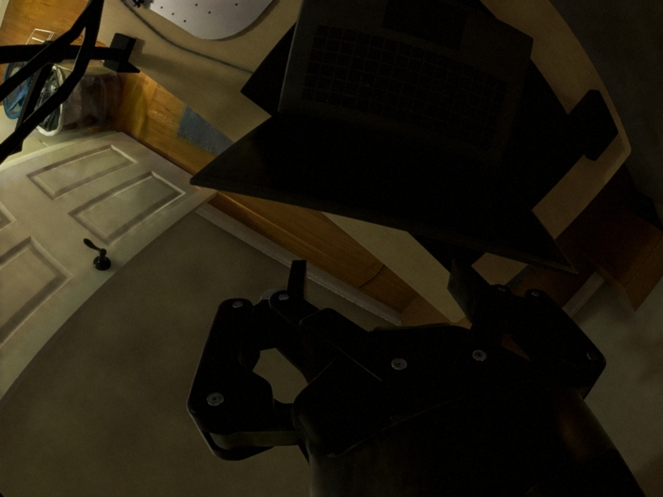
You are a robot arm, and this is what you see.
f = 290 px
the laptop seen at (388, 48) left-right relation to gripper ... right
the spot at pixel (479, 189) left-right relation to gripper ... right
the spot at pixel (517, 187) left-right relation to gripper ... right
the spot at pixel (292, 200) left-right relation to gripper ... left
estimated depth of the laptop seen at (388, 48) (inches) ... 12.2
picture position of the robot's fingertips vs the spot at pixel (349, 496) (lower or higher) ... higher
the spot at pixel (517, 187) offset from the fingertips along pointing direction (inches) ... 9.4
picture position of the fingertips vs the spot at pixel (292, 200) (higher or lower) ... lower
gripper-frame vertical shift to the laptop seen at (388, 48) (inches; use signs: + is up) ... 8.1
